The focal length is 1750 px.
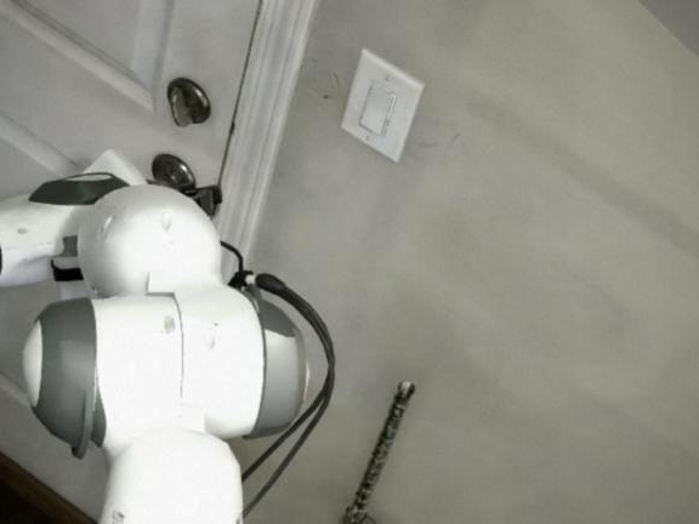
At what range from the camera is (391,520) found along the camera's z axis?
2394mm

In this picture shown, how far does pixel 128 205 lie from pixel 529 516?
99.7cm

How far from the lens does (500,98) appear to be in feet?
5.98

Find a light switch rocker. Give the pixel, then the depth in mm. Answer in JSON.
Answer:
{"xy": [374, 112], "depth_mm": 1922}

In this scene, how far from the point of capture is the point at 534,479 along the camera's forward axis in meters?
2.17

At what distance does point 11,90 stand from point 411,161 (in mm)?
638

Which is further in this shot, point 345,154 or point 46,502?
point 46,502

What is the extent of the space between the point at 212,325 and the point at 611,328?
2.407 feet

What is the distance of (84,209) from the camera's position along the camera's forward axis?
1.65 meters

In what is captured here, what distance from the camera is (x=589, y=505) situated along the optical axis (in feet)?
7.00

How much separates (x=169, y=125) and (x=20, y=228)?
0.52 meters

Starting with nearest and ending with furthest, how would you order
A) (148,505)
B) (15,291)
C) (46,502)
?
(148,505), (15,291), (46,502)

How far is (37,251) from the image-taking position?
1.67 meters

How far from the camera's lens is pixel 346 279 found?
84.18 inches

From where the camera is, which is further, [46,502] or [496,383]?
[46,502]

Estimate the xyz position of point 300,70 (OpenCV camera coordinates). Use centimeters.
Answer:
(-5.5, -21.5, 196.0)

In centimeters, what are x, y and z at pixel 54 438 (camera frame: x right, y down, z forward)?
(-47.5, 28.4, 280.3)

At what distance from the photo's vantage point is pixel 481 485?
223.4 cm
